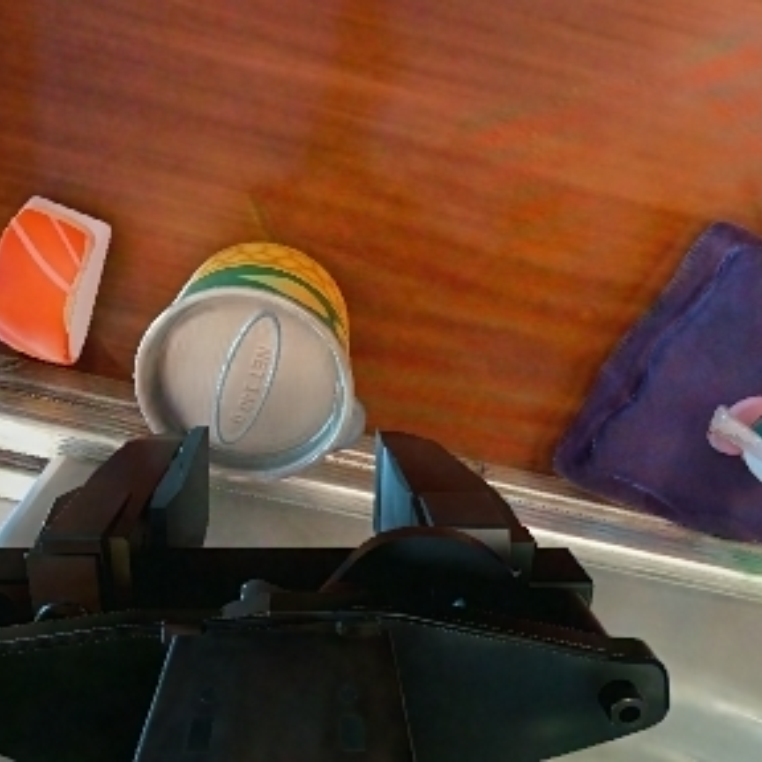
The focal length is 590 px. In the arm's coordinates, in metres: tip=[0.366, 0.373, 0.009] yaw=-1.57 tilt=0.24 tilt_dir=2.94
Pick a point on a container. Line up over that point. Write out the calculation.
Container: at (295, 377)
Where the gripper would land: (305, 372)
Error right in the picture ≈ -0.003 m
Error up in the picture ≈ -0.001 m
Picture right, in the arm's axes = (cos(yaw), sin(yaw)) = (cos(-1.57), sin(-1.57)) = (0.001, -1.000)
Picture up, in the arm's axes = (-sin(yaw), cos(yaw)) = (1.000, 0.001)
Move = error right · picture right + error up · picture up = -0.003 · (0.001, -1.000) + (-0.001) · (1.000, 0.001) = (-0.001, 0.003) m
Target = tip + move = (0.366, 0.373) + (-0.001, 0.003) = (0.365, 0.376) m
Length of the move = √((-0.001)² + 0.003²) = 0.003 m
Lined up to begin with (within 0.02 m)? 0.003 < 0.02, so yes
